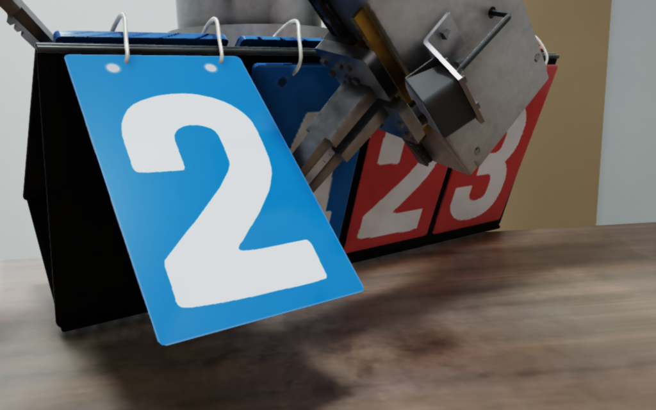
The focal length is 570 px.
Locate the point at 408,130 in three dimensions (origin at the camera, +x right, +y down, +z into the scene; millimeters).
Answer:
(38, -35, 269)

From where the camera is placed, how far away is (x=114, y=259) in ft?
1.00

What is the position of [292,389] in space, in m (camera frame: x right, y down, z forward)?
(-0.015, 0.079, 0.243)

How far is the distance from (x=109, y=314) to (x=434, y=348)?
0.588 ft

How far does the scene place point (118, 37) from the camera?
261 millimetres

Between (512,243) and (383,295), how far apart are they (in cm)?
16.0

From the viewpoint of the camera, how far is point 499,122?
0.30 metres

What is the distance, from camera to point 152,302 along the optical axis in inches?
7.30

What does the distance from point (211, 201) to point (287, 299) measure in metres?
0.05

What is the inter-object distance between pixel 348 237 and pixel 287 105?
122 millimetres

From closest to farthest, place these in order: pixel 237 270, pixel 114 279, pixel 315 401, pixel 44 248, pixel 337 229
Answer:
pixel 237 270, pixel 315 401, pixel 114 279, pixel 44 248, pixel 337 229

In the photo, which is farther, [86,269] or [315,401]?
[86,269]

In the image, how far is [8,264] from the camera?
437mm

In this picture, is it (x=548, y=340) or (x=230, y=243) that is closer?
(x=230, y=243)

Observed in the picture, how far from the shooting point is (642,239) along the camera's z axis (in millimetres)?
460

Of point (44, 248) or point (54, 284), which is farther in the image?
point (44, 248)

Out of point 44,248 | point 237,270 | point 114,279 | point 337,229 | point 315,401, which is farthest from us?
point 337,229

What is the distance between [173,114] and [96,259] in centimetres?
10.4

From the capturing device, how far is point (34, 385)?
25.2 centimetres

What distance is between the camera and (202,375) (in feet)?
0.84

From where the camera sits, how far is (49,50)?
0.24m

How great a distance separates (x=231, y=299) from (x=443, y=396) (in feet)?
0.33

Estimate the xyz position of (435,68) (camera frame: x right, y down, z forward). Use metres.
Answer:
(0.046, -0.058, 0.242)
